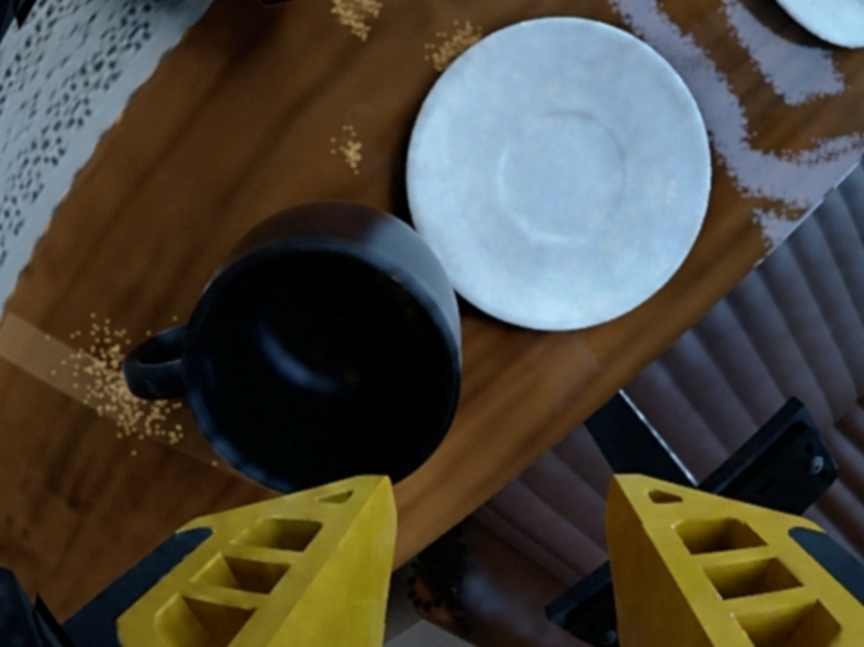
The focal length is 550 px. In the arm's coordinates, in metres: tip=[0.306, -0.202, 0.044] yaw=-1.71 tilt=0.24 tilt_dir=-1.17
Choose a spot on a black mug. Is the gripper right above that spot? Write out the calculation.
Black mug: pixel (339, 369)
Spot straight below the gripper: (456, 359)
Gap right in the picture: about -0.044 m
Gap up in the picture: about -0.033 m
Picture right, in the arm's axes = (cos(yaw), sin(yaw)) = (cos(-1.71), sin(-1.71)) = (-0.139, -0.990)
Picture up, in the arm's axes = (-sin(yaw), cos(yaw)) = (0.990, -0.139)
Move = gap right * picture right + gap up * picture up = -0.044 * (-0.139, -0.990) + (-0.033) * (0.990, -0.139) = (-0.027, 0.048) m
Target = tip + move = (0.306, -0.202) + (-0.027, 0.048) = (0.279, -0.154) m
Distance to move = sqrt((-0.027)^2 + 0.048^2) = 0.055 m
Lined up (within 0.02 m)? 0.055 >= 0.02, so no
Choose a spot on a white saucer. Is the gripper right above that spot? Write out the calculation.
White saucer: pixel (570, 155)
Spot straight below the gripper: (456, 359)
Gap right in the picture: about 0.059 m
Gap up in the picture: about 0.051 m
Picture right, in the arm's axes = (cos(yaw), sin(yaw)) = (cos(-1.71), sin(-1.71)) = (-0.139, -0.990)
Picture up, in the arm's axes = (-sin(yaw), cos(yaw)) = (0.990, -0.139)
Move = gap right * picture right + gap up * picture up = 0.059 * (-0.139, -0.990) + 0.051 * (0.990, -0.139) = (0.042, -0.065) m
Target = tip + move = (0.306, -0.202) + (0.042, -0.065) = (0.348, -0.267) m
Distance to move = sqrt(0.042^2 + (-0.065)^2) = 0.077 m
Lined up (within 0.02 m)? 0.077 >= 0.02, so no
